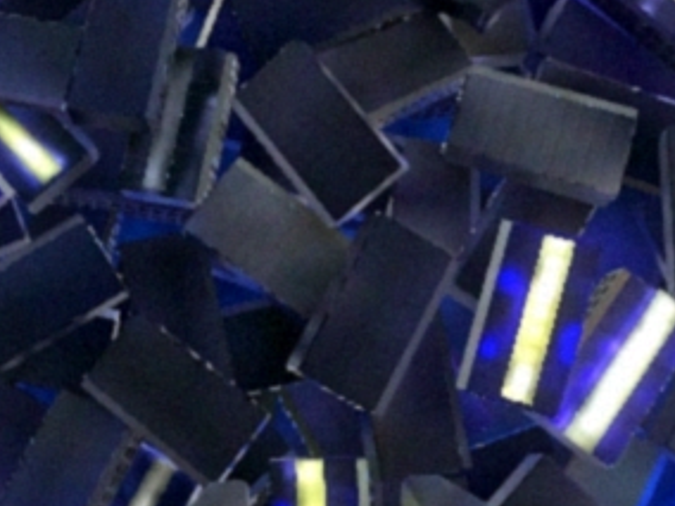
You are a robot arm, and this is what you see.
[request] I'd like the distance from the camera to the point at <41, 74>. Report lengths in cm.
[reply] Somewhere near 12.2 cm.
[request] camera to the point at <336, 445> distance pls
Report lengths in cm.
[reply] Roughly 13.0 cm from the viewpoint.
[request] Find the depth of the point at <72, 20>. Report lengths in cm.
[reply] It's 13.5 cm away.
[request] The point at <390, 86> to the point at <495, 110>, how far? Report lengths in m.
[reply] That's roughly 0.015 m.
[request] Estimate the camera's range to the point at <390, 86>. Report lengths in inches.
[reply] The depth is 5.1 in.
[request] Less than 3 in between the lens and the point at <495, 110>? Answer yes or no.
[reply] No
